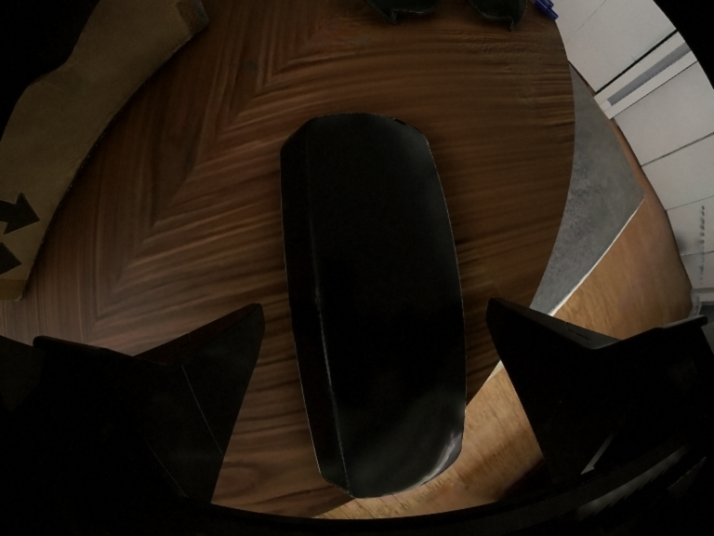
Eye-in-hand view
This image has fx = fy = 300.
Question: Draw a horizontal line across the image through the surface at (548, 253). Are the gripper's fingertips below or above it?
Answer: Below

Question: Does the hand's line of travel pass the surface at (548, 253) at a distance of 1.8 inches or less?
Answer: No

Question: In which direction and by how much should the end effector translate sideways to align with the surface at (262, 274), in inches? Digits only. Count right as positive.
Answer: -1.9

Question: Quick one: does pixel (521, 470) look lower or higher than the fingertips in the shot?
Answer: Lower

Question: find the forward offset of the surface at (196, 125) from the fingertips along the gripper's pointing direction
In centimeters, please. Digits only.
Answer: 5.1

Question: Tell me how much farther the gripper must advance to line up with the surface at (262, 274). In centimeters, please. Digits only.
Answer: 2.1

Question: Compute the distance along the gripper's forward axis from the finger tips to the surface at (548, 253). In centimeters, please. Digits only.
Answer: 3.4

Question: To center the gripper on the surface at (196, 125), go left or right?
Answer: left

